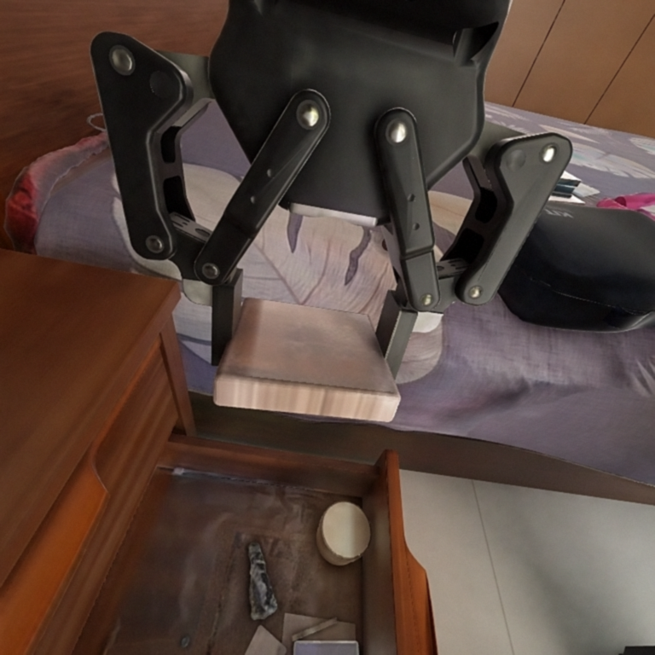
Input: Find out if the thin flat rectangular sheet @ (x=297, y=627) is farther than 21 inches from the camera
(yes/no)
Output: no
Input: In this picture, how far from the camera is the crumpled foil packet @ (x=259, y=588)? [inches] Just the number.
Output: 15.6
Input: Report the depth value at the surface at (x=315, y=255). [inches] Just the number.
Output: 14.2
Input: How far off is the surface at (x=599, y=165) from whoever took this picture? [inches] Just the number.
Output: 39.4
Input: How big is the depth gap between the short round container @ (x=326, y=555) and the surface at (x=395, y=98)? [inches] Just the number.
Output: 13.1
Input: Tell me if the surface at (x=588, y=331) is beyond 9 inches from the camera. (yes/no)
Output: yes
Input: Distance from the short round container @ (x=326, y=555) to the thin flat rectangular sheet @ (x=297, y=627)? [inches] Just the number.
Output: 3.1
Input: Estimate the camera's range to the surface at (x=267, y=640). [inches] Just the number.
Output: 14.7
